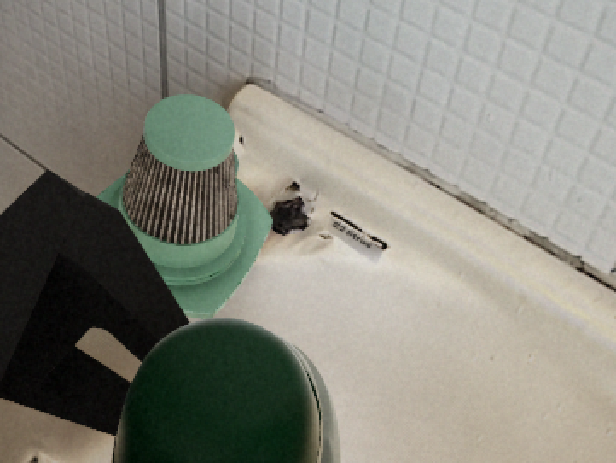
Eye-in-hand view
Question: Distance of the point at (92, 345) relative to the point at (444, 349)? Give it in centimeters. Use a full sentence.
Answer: From the point at (444, 349) to the point at (92, 345) it is 22.2 cm.

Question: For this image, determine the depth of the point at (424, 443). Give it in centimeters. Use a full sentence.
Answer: Relative to the camera, the point at (424, 443) sits at a depth of 60.9 cm.

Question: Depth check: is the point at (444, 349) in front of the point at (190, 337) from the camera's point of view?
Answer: Nope.

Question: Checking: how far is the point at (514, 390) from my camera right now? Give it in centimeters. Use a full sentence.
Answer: Seen from the camera, the point at (514, 390) lies at a depth of 55.7 cm.

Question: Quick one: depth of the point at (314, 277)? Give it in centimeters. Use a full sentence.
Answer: The estimated depth of the point at (314, 277) from the camera is 55.6 cm.

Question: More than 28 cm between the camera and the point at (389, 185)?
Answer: Yep.

